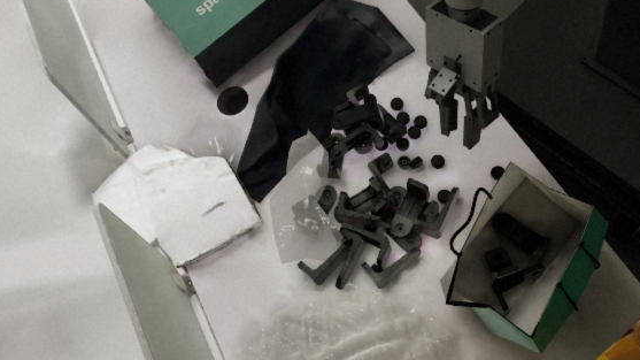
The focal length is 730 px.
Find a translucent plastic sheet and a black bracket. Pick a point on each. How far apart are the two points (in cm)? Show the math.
Translucent plastic sheet: pixel (300, 215), depth ≈ 115.8 cm
Black bracket: pixel (521, 234), depth ≈ 111.0 cm
Offset across the image ≈ 33.6 cm
Depth offset = 115.8 − 111.0 = 4.8 cm
Total distance = √(offset across the image² + depth offset²) = √(33.6² + 4.8²) = 33.9 cm
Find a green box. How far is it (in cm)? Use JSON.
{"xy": [243, 37], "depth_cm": 133.8}
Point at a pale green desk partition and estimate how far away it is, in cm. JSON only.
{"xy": [139, 270], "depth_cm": 97.6}
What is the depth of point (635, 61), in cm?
148.3
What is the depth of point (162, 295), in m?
1.022
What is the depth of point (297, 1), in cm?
138.0
